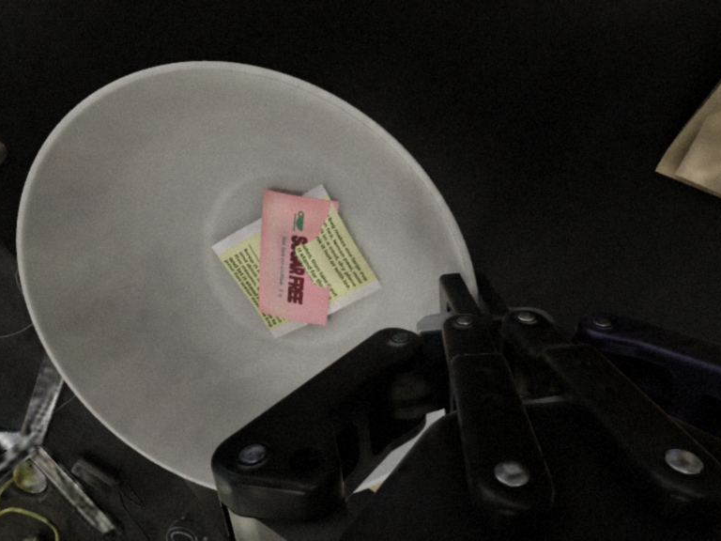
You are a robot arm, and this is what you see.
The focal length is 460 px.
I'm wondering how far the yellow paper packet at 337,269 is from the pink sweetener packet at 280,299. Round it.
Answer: 0.03 meters
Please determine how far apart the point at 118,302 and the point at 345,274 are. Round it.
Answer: 0.10 meters
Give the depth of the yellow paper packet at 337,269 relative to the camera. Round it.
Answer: 0.21 meters
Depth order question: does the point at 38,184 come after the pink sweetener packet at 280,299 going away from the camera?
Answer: no
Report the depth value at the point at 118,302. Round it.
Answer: 0.21 meters
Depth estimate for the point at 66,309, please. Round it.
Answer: 0.20 meters
